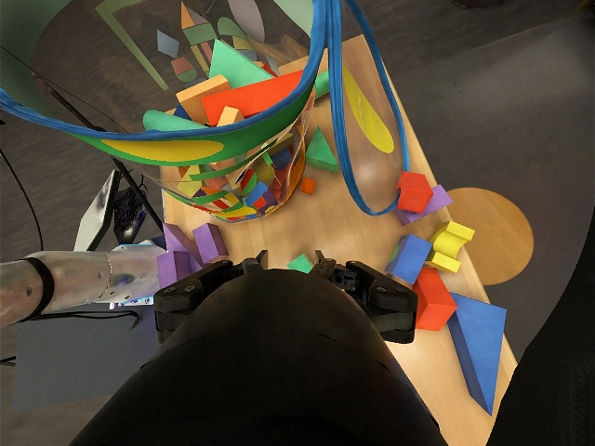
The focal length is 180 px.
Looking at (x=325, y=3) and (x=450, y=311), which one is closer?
(x=325, y=3)

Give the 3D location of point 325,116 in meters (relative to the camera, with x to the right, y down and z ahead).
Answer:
(0.065, -0.244, 0.405)

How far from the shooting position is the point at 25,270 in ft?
0.88

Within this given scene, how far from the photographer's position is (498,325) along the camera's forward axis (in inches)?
10.12

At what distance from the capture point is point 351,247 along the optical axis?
34.6 centimetres

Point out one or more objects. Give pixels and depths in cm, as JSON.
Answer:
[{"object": "small red block", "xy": [412, 194], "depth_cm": 27.6}, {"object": "small yellow arch block", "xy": [456, 235], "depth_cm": 28.8}, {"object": "purple block", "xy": [210, 246], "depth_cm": 35.8}, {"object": "blue wedge block", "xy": [468, 323], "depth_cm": 26.4}]

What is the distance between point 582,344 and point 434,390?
434 millimetres

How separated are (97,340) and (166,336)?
2.457 feet

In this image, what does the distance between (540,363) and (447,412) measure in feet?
1.49

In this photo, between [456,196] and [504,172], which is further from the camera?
[504,172]

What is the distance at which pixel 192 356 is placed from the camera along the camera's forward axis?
0.091 feet

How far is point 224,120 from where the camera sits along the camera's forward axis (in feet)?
0.70

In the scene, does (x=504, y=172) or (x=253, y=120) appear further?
(x=504, y=172)

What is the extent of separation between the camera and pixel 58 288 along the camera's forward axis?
302mm

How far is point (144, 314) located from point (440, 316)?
2.372 ft

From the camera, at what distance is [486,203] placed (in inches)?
23.78

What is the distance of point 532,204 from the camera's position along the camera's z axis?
3.768ft

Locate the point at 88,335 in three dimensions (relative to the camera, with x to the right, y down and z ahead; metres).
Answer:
(-0.631, 0.342, 0.536)
